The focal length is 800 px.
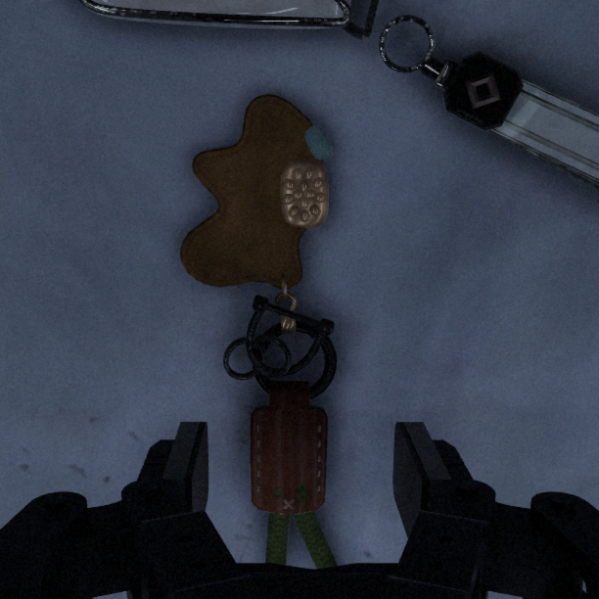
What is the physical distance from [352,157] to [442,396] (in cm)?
7.6

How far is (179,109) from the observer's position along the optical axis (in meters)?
0.22

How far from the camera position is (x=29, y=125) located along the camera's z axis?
0.22 m

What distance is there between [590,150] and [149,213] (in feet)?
0.38

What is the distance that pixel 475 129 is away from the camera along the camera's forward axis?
22.2cm

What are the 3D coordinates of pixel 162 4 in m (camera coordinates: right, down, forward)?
(-0.033, -0.072, 0.197)

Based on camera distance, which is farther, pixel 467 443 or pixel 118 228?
pixel 467 443

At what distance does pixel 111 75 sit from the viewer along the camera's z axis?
8.44 inches

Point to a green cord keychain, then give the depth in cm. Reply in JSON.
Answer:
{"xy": [276, 157], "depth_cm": 21.8}

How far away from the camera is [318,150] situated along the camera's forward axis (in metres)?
0.22

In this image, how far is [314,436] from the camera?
232 millimetres

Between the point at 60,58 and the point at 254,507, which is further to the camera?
the point at 254,507

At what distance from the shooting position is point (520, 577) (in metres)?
0.16

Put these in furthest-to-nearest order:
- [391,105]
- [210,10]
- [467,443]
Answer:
1. [467,443]
2. [391,105]
3. [210,10]

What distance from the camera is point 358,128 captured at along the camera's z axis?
0.724 feet

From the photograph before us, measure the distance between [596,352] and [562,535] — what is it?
0.322ft

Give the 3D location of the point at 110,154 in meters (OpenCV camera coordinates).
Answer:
(-0.052, -0.040, 0.219)

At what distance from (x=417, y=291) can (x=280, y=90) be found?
0.07 meters
